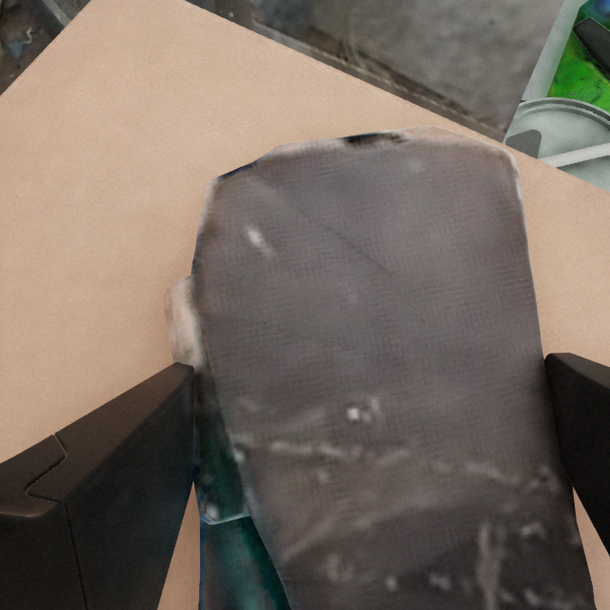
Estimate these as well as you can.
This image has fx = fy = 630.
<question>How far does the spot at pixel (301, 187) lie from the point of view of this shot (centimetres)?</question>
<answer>Roughly 12.1 centimetres.</answer>
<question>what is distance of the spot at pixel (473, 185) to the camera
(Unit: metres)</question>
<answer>Roughly 0.121 metres.</answer>
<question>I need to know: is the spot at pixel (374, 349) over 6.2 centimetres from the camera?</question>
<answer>Yes.</answer>
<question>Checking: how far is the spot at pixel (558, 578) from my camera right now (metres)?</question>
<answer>Roughly 0.098 metres.</answer>
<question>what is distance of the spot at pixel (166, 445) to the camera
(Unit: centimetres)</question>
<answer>Roughly 9.0 centimetres.</answer>
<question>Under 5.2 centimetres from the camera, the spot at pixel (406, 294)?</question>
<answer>No.</answer>
